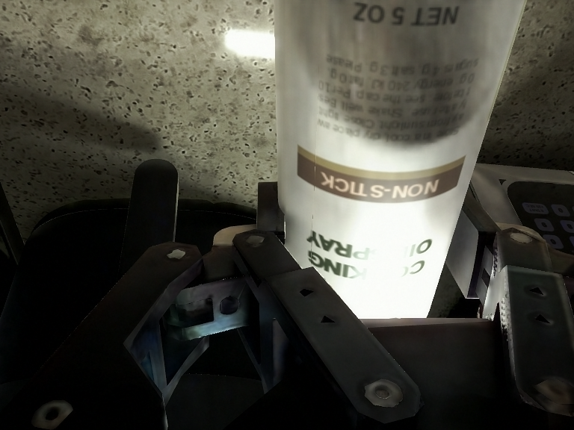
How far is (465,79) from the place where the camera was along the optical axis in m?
0.10

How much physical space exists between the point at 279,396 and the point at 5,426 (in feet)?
0.13

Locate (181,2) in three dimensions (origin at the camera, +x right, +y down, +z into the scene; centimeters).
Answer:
(-6.4, -13.0, 30.9)

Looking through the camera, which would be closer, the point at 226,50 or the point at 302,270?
the point at 302,270

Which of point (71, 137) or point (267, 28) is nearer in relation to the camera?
point (267, 28)

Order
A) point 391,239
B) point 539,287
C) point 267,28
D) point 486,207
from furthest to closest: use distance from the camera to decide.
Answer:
point 486,207, point 267,28, point 391,239, point 539,287

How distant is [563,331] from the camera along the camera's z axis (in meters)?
0.09

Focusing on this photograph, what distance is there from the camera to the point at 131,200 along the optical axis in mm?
351

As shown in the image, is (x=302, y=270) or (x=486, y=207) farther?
(x=486, y=207)

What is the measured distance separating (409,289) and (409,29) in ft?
0.25

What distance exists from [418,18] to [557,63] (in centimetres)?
32.2

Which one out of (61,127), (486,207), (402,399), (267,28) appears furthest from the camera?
(61,127)

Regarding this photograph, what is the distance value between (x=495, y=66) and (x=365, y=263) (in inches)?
2.22

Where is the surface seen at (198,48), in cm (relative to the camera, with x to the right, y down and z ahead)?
(-5.8, -10.9, 33.1)

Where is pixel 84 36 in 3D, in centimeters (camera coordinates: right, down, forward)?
(-12.9, -11.4, 32.1)

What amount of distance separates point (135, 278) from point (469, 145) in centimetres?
7.9

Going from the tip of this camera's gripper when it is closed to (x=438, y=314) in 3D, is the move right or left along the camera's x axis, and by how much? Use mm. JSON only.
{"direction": "right", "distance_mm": 97}

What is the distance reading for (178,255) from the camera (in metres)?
0.12

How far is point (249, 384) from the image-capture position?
0.34 metres

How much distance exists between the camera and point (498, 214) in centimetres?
34.1

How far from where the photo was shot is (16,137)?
14.81 inches

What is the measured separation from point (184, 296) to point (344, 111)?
0.05m

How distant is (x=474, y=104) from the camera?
0.10m

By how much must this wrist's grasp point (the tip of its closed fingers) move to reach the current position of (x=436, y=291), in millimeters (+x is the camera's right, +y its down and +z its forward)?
(97, 65, 233)

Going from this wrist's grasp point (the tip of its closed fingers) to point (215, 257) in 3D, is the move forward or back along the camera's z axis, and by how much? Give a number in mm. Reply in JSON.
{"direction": "back", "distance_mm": 46}

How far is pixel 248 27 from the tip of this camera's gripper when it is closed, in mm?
196

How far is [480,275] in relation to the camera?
0.448 ft
